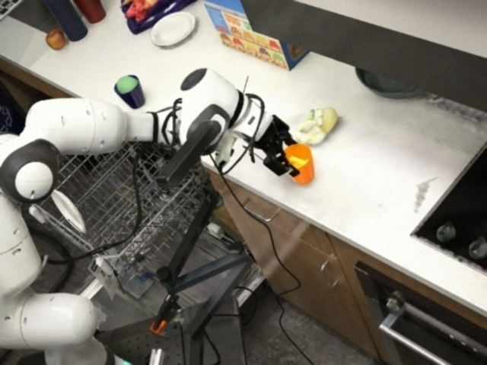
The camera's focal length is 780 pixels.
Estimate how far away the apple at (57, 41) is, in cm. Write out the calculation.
Physical size ≈ 6.6 cm
Edges: (49, 32), (63, 47)
Size in pixels = √((63 - 49)² + (47 - 32)²) = 21 px
Distance = focal length × physical size / size in pixels = 780 × 6.6 / 21 = 245.1 cm
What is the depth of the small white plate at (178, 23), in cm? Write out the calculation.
Physical size ≈ 15.5 cm
Edges: (150, 39), (194, 17)
Size in pixels = √((194 - 150)² + (39 - 17)²) = 49 px
Distance = focal length × physical size / size in pixels = 780 × 15.5 / 49 = 246.7 cm
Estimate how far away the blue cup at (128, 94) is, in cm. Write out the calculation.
Physical size ≈ 6.7 cm
Edges: (121, 99), (141, 86)
Size in pixels = √((141 - 121)² + (99 - 86)²) = 24 px
Distance = focal length × physical size / size in pixels = 780 × 6.7 / 24 = 217.8 cm
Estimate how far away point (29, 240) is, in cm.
148.1
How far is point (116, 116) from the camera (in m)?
1.507
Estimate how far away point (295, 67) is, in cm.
217.3
